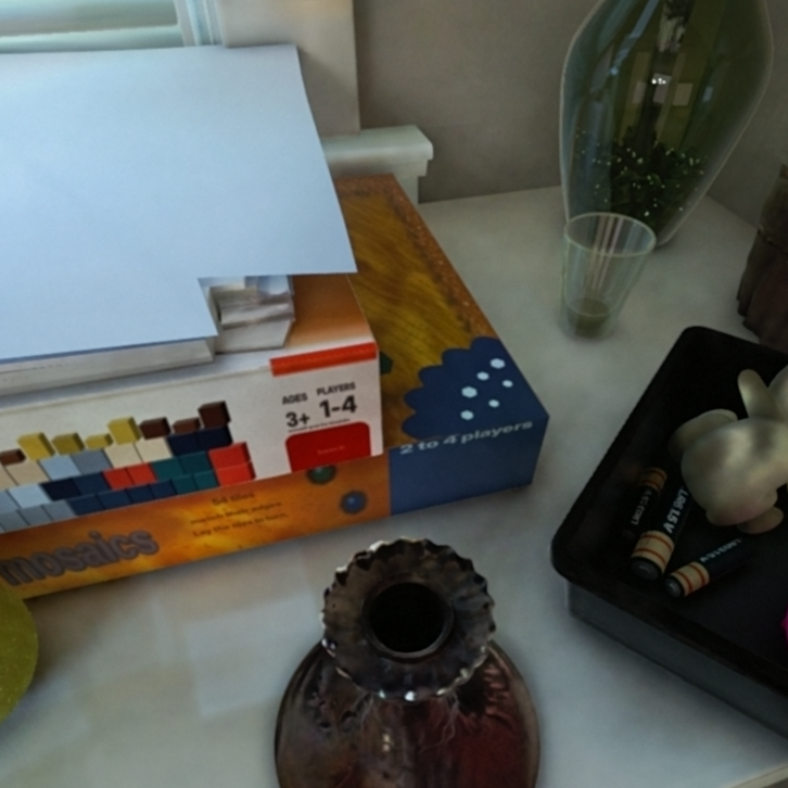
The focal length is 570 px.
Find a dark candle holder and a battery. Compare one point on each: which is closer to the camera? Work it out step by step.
Dark candle holder: at (397, 782), depth ≈ 18.1 cm
Battery: at (655, 475), depth ≈ 27.0 cm
Compare the depths: 18.1 < 27.0
Answer: dark candle holder
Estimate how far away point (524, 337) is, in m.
0.365
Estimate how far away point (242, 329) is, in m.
0.188
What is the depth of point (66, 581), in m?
0.237
